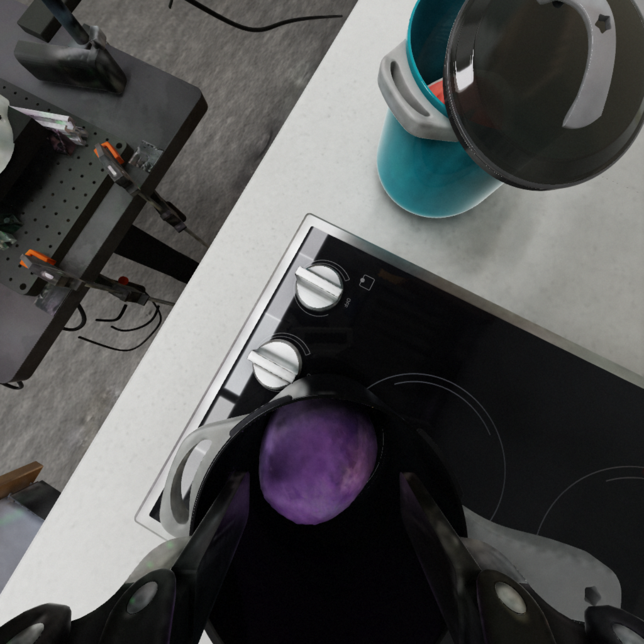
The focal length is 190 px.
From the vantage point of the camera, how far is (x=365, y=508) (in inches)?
5.39

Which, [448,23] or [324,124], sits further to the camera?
[324,124]

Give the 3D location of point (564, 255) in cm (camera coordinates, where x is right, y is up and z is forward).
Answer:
(22.4, 6.1, 17.3)

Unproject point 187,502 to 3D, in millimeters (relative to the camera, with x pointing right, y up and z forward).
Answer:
(-110, -147, 153)

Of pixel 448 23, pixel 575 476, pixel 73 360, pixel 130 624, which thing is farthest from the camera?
pixel 73 360

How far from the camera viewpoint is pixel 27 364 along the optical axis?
0.308m

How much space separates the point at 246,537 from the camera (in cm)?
10.5

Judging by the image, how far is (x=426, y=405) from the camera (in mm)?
157

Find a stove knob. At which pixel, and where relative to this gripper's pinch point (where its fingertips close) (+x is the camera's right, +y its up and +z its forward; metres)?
(322, 287), offset (-0.001, 0.106, 0.053)

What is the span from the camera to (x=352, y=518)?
0.443 feet

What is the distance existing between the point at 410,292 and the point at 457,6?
7.18 inches

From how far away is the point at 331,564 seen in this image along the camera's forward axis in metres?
0.111

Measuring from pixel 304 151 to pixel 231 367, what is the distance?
0.716 ft

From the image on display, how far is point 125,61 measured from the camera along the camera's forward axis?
35.1cm

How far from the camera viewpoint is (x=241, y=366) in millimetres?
162

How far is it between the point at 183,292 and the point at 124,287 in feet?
1.064

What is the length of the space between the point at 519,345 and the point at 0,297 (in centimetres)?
72.6

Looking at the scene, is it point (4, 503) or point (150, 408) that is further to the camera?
point (4, 503)
